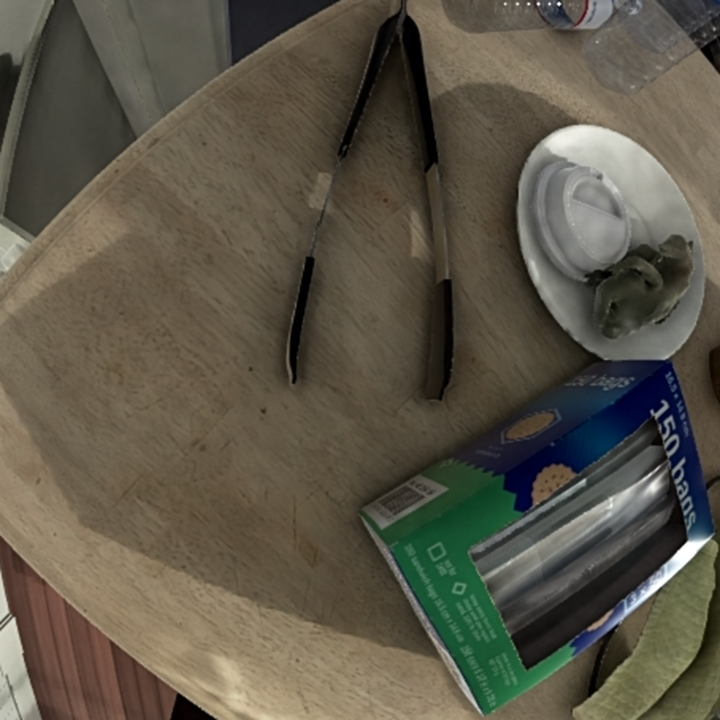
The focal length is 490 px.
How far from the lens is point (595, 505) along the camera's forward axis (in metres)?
0.247

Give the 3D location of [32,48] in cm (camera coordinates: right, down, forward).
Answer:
(-29.2, -30.4, 32.4)

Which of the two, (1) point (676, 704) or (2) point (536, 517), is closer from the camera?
(2) point (536, 517)

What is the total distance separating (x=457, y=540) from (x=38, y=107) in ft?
1.698

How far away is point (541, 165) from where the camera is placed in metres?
0.306

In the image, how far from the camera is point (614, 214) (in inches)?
12.09

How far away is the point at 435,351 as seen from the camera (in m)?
0.288

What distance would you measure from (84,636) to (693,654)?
1.361m

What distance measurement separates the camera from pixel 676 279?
11.65 inches

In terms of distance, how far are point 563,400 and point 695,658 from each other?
262 mm

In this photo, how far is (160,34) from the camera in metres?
0.534

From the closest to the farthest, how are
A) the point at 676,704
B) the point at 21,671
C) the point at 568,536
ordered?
1. the point at 568,536
2. the point at 676,704
3. the point at 21,671

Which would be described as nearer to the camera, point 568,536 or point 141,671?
point 568,536

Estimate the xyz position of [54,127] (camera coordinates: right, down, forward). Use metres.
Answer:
(-0.315, -0.260, 0.416)

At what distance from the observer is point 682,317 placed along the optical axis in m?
0.326

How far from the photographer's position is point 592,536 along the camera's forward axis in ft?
0.838

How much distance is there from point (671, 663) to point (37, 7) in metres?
0.794
